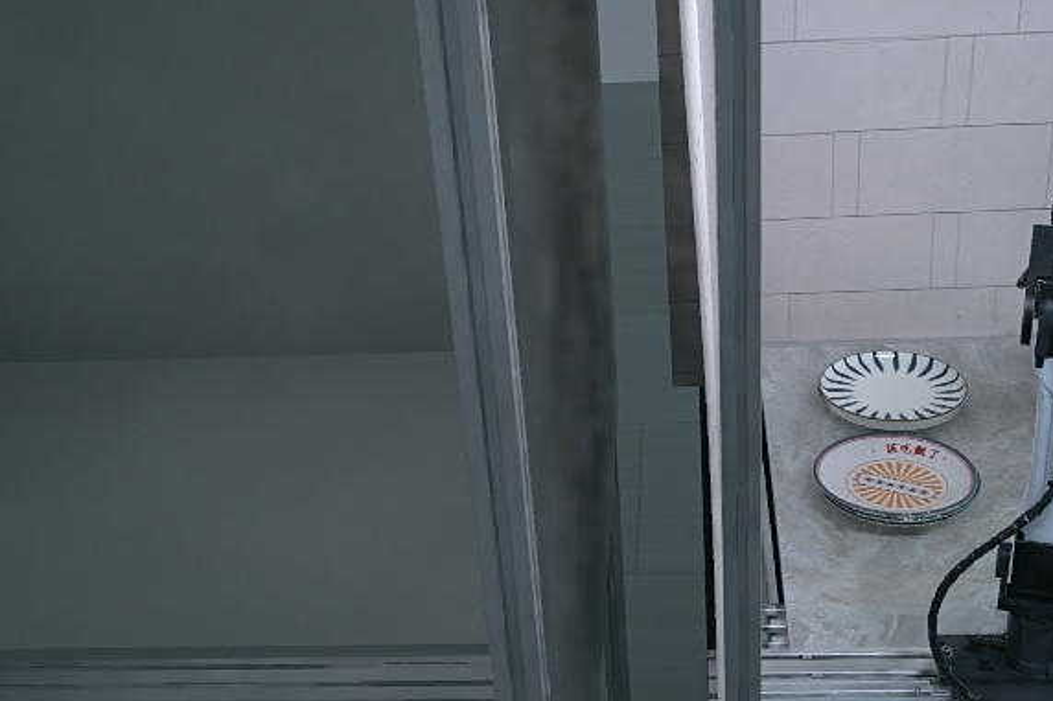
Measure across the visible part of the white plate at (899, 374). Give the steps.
True size ≈ 20.2 cm
Edge pixels: (819, 388), (967, 388)
Apparent size = 967 − 819 = 148 px
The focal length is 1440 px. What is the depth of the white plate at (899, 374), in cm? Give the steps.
Distance from the camera = focal length × true size ÷ apparent size = 1440 × 20.2 ÷ 148 = 196.5 cm
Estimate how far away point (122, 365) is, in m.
2.251
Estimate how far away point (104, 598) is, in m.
1.722
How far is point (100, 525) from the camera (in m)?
1.861
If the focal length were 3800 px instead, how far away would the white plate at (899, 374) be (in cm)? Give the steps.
Distance from the camera = focal length × true size ÷ apparent size = 3800 × 20.2 ÷ 148 = 518.6 cm
